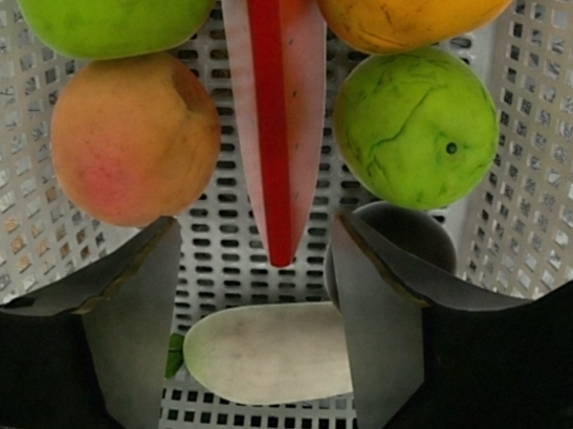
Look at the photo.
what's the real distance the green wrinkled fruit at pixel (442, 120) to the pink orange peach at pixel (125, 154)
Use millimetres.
As the crow flies, the green wrinkled fruit at pixel (442, 120) to the pink orange peach at pixel (125, 154) is 113 mm.
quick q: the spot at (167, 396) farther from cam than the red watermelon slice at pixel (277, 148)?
Yes.
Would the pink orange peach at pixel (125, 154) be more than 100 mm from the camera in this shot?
Yes.
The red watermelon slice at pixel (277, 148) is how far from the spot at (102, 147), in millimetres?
A straight line from the spot at (102, 147) to the red watermelon slice at pixel (277, 148) would be 64 mm long.
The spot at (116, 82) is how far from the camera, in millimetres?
The range from the camera to the spot at (116, 82) is 176 mm.
